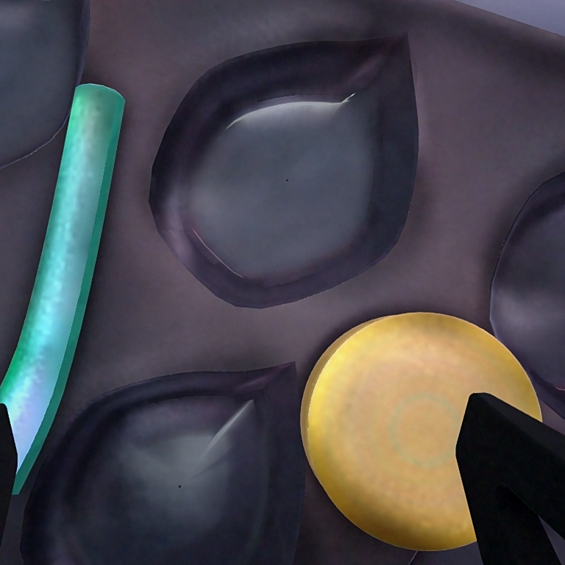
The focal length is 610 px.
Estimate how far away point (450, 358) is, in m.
0.146
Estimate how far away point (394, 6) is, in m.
0.172
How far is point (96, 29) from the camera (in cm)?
17.2
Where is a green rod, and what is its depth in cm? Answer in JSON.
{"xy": [86, 178], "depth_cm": 15.4}
